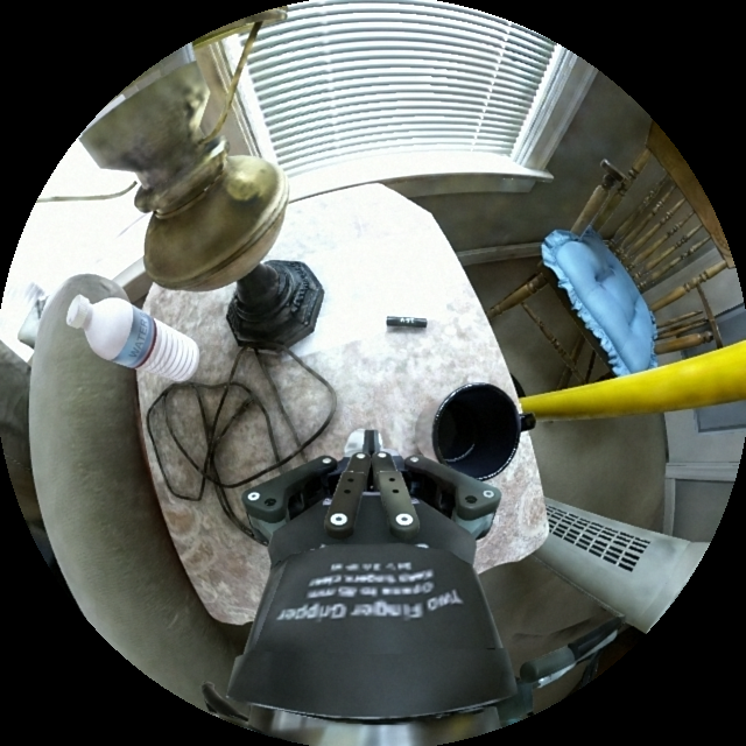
how much further does the gripper need to advance to be level with the black mug at pixel (x=483, y=429)
(in cm) Answer: About 7.4 centimeters
How far left or right of the fingertips is the black mug at pixel (x=483, y=429), in cm? Answer: Right 12.4 centimeters
I need to know whether the yellow pole at pixel (x=590, y=400) is less than 60 centimeters from the hand's fingertips. (Y/N) Answer: Y
Left or right of the gripper: the dark brown cable at pixel (x=209, y=455)? Answer: Left
